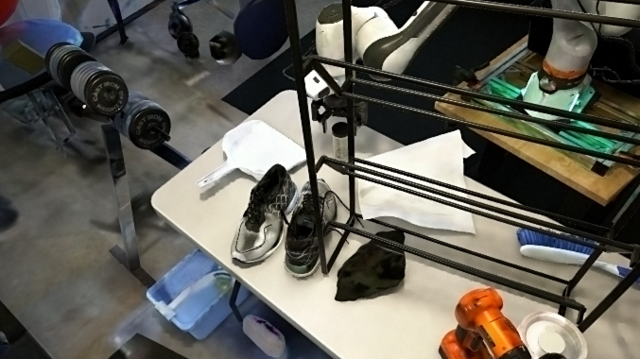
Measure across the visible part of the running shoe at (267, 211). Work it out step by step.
Actual size ≈ 26.6 cm
Edges: (247, 263), (285, 168)
Apparent size = sqrt((285 - 247)^2 + (263 - 168)^2) = 102 px
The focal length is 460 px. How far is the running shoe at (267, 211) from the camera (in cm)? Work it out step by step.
Distance = focal length * actual size / apparent size = 460 * 26.6 / 102 = 120.0 cm
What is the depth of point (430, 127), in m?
2.567
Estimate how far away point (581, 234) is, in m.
0.695
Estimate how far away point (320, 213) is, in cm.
91.5
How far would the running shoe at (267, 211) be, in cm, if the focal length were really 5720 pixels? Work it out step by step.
Distance = focal length * actual size / apparent size = 5720 * 26.6 / 102 = 1491.7 cm
